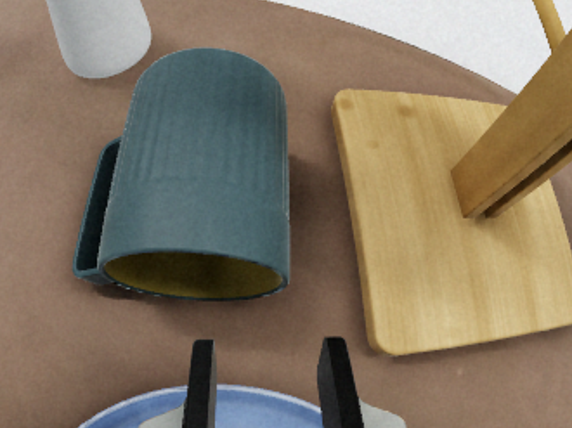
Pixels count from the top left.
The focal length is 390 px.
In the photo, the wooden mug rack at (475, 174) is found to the right of the gripper.
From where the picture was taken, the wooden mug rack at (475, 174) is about 7.2 inches away.
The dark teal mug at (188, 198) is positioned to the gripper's left.
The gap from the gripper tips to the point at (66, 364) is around 5.0 inches.
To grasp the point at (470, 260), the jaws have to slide right.
